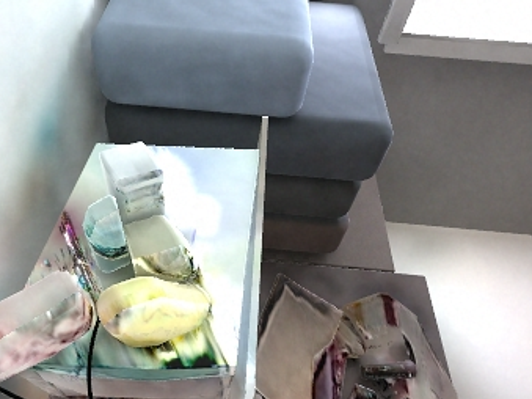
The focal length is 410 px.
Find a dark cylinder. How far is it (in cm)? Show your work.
Location: (386, 368)
Opposite edges: (359, 369), (417, 369)
Apparent size = 417 - 359 = 58 px
Physical size ≈ 11.5 cm
Depth = focal length · physical size / apparent size = 410 · 11.5 / 58 = 81.3 cm
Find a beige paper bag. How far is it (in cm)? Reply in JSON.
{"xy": [291, 324], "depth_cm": 84.8}
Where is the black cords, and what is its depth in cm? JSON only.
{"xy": [88, 371], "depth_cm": 37.8}
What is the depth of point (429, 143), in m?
1.330
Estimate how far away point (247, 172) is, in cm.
55.0
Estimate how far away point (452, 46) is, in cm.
105.3
